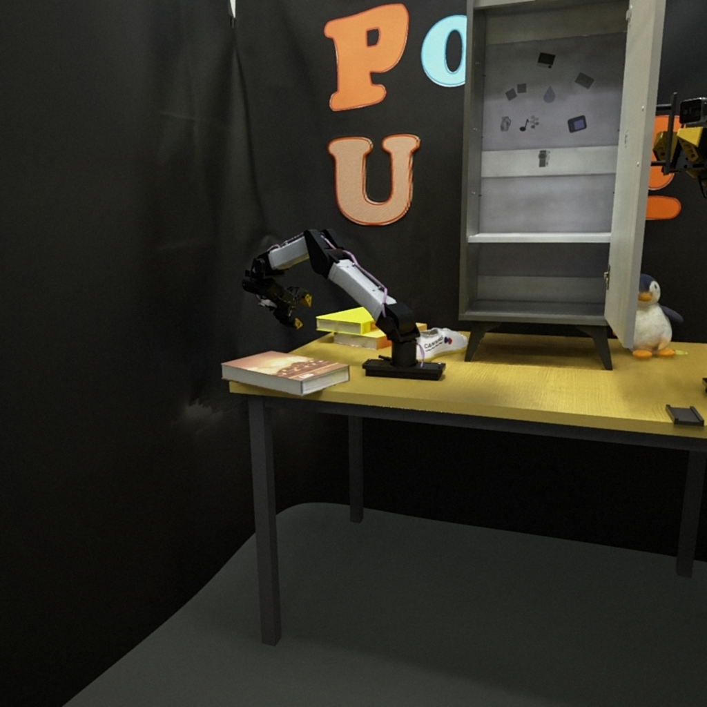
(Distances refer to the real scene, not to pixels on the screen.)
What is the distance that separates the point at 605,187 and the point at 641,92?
1.927 feet

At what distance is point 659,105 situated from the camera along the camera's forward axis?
1068 mm

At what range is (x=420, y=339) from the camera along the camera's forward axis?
1.602 metres

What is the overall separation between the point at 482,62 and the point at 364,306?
2.541 ft

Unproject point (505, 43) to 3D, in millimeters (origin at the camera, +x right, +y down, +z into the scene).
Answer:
(420, -861, 1671)

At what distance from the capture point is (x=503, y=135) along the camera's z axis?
1.727 metres

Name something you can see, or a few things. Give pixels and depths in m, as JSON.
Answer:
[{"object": "grey cabinet", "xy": [596, 121], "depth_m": 1.648}, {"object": "brown book", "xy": [283, 373], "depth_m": 1.375}, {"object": "yellow book", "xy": [356, 321], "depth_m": 1.808}]

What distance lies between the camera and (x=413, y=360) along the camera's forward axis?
1.459 metres

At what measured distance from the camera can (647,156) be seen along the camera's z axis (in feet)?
3.488

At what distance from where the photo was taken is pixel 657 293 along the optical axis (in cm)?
161.9

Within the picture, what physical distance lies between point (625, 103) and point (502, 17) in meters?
0.546

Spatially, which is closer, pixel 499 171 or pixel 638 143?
pixel 638 143

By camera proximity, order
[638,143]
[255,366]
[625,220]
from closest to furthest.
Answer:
[638,143]
[625,220]
[255,366]

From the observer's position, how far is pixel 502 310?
1.628 metres

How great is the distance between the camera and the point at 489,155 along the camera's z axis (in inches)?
68.67

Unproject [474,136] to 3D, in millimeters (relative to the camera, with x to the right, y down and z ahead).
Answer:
(316, -567, 1573)

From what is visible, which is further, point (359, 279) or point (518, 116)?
point (518, 116)

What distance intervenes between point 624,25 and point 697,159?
0.719m
